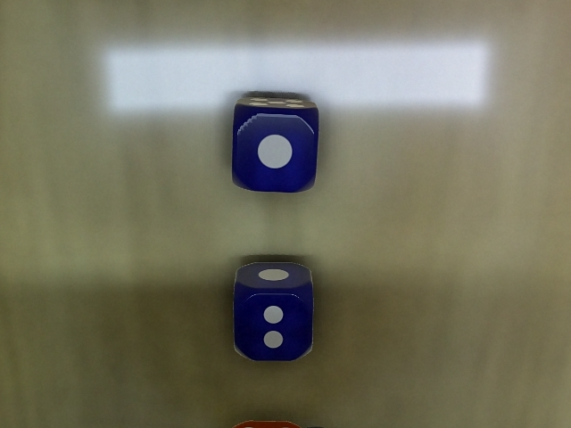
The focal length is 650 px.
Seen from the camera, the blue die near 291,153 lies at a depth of 3.6 in.
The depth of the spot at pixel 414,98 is 4.0 in.
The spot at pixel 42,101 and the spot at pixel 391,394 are 3.0 in apart.
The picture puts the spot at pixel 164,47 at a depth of 3.9 in.
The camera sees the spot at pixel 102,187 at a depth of 4.1 in.
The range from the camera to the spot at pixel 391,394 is 4.6 in.
